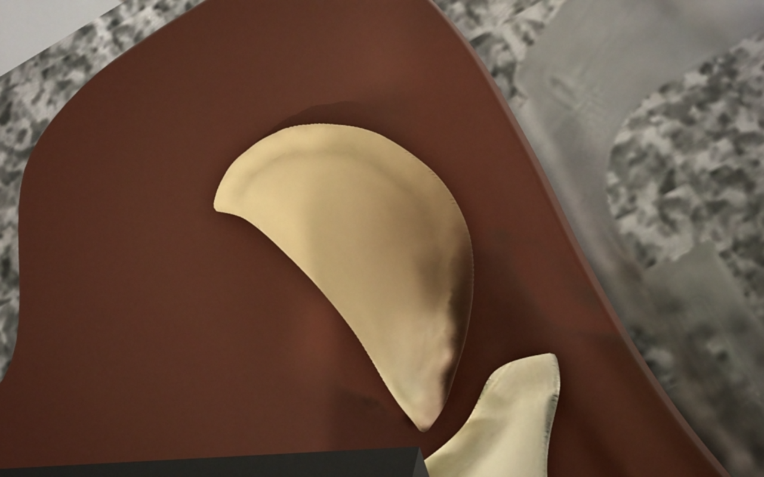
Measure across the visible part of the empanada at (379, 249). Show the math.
True span ≈ 4.5 cm
Edges: (327, 298), (447, 188)
Span in pixels = √((447 − 327)² + (298 − 188)²) = 163 px
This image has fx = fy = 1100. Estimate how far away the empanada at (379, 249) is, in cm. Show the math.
Depth = focal length × true span ÷ span in pixels = 1100 × 4.5 ÷ 163 = 30.4 cm
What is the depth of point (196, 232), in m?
0.339
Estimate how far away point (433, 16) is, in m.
0.334
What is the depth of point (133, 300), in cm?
34.0
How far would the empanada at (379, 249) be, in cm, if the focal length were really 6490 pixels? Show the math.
Depth = focal length × true span ÷ span in pixels = 6490 × 4.5 ÷ 163 = 179.2 cm
